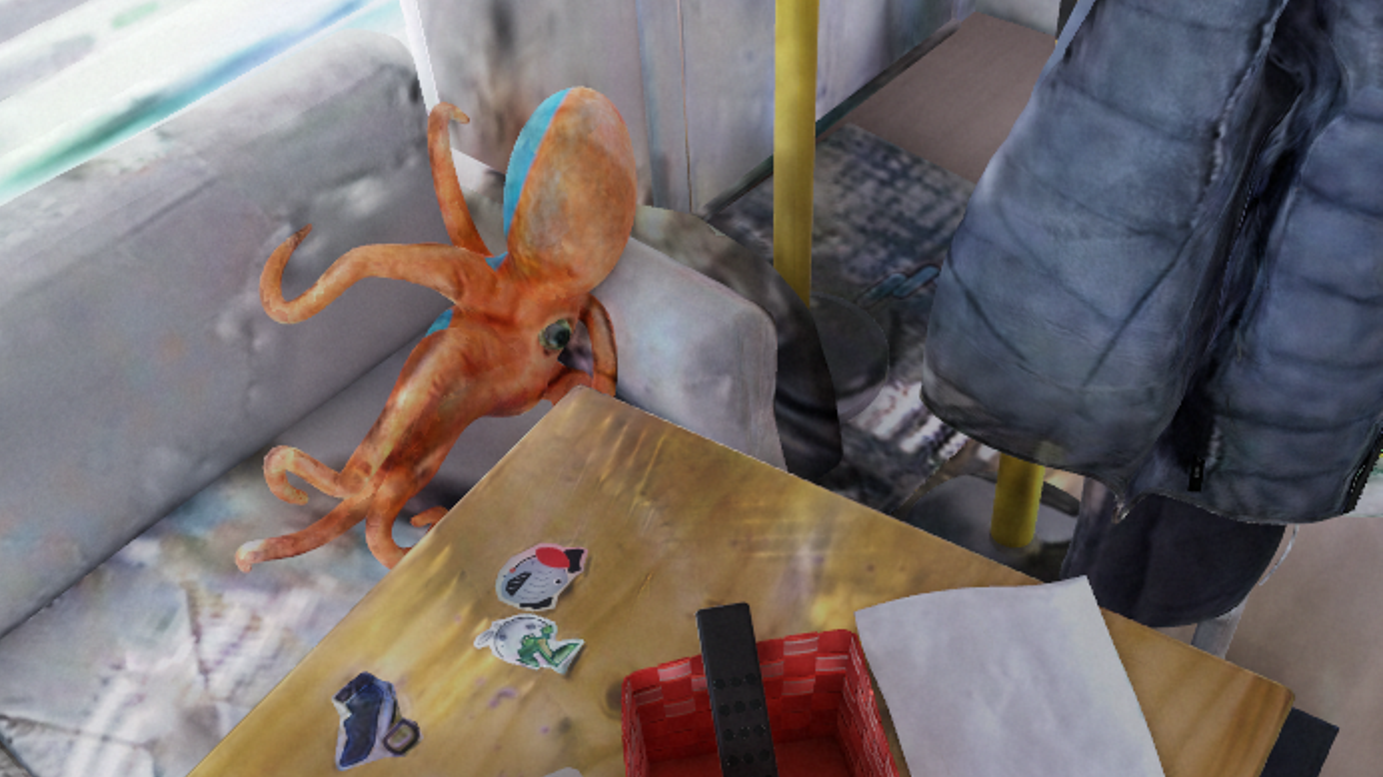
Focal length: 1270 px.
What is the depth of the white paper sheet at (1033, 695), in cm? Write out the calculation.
Real size ≈ 13.7 cm
Edges: (899, 742), (1122, 665)
Size in the image = √((1122 - 899)² + (742 - 665)²) = 236 px
Distance from the camera = focal length × real size / size in the image = 1270 × 13.7 / 236 = 73.7 cm
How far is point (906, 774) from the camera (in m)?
0.69
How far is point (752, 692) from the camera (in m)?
0.64
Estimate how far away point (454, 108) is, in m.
1.62
